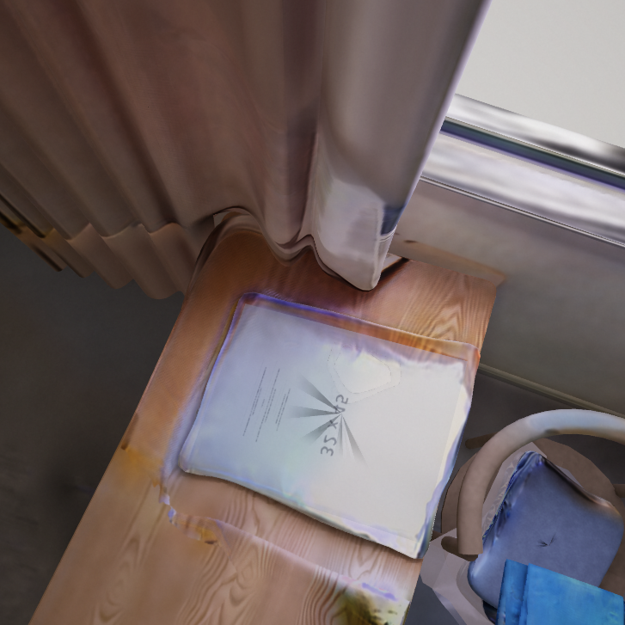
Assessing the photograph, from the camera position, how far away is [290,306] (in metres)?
1.109

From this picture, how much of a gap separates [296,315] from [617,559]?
3.014 ft

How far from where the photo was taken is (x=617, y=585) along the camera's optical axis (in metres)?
1.265

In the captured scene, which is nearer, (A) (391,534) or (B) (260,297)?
(A) (391,534)

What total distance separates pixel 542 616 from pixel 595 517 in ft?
1.380

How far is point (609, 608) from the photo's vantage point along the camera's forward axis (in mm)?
909

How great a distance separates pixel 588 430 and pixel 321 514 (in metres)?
0.533

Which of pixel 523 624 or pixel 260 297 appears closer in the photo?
pixel 523 624

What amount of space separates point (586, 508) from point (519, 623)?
440 mm

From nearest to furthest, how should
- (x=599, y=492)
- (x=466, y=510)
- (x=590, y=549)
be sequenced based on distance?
(x=466, y=510) → (x=590, y=549) → (x=599, y=492)

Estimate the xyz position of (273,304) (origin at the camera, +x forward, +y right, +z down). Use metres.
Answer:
(1.111, -0.075, -0.015)

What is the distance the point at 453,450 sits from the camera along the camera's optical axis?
1033 millimetres

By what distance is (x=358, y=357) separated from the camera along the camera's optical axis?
1071 mm

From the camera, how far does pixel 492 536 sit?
3.969 ft

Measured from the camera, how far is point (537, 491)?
123.9cm

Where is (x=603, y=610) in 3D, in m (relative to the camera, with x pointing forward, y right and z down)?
(0.905, 0.460, 0.472)

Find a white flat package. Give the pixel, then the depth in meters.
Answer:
(289, 388), 1.055 meters

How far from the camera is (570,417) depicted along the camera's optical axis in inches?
42.96
